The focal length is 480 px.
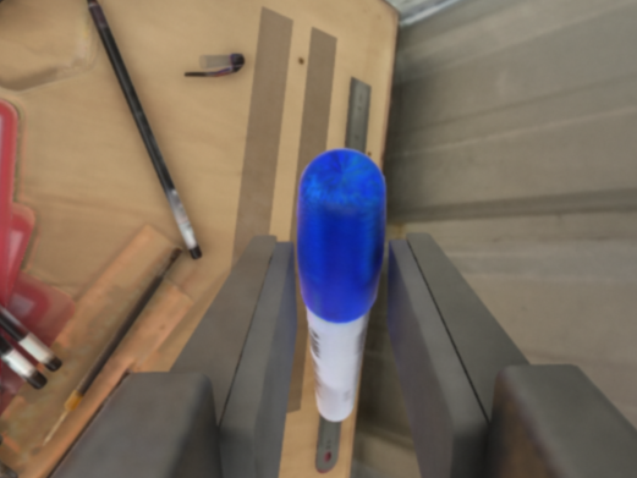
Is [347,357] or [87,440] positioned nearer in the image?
[87,440]

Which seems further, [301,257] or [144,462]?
[301,257]

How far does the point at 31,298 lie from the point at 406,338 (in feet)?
0.821

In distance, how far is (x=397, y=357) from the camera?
76mm

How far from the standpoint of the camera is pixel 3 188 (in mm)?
248

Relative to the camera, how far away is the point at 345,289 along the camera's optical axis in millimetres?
82

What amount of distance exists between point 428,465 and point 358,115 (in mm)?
384

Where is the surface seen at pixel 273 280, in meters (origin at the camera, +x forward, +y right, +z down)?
(0.070, -0.006, 0.006)

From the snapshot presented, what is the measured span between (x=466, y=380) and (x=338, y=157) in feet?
0.120

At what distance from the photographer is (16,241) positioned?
252 millimetres

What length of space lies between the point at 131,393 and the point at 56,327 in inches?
10.33

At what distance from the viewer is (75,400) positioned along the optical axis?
0.265 metres

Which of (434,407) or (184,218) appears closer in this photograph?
(434,407)

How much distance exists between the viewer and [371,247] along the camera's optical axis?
0.244 feet

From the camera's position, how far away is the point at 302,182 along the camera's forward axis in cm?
6.9

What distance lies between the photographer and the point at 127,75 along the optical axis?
28.6 centimetres

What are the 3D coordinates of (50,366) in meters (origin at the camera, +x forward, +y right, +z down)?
(0.253, -0.138, 0.066)
